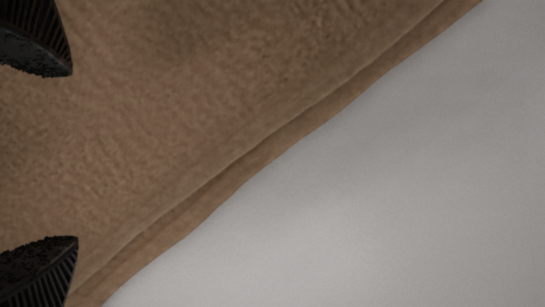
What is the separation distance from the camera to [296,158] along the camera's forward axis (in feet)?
0.90

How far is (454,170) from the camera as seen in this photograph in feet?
0.94

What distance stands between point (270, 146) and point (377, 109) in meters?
0.06

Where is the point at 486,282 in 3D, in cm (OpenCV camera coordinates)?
(12.5, 7.5, 32.0)

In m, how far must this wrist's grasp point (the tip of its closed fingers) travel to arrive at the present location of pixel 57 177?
0.06

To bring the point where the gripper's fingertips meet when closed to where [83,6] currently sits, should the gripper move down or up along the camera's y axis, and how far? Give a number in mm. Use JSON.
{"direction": "up", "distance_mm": 61}

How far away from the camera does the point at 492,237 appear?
0.31 metres

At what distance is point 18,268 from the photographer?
0.509ft

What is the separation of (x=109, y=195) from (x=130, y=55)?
6.8cm

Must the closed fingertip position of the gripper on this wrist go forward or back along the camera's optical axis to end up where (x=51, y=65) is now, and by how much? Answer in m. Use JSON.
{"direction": "back", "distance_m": 0.021}

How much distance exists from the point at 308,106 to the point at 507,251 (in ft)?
0.50

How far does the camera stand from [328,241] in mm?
296

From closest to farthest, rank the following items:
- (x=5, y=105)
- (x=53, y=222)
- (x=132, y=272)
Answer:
(x=5, y=105)
(x=53, y=222)
(x=132, y=272)

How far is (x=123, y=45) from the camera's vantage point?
0.23 metres

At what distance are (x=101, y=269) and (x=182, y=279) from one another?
42mm

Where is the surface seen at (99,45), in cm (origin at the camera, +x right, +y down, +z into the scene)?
(-7.3, -4.6, 23.3)

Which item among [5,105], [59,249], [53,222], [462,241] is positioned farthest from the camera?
[462,241]

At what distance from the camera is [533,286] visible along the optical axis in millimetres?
325

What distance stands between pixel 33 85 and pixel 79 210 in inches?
2.47

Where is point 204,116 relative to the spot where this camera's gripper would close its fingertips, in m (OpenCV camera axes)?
(0.043, -0.018, 0.050)

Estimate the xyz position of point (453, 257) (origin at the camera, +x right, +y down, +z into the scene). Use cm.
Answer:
(10.2, 5.9, 31.0)

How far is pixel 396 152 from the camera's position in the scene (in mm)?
280

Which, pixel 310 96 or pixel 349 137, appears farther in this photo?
pixel 349 137

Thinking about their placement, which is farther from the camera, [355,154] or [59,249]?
[355,154]

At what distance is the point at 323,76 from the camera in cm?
24.9
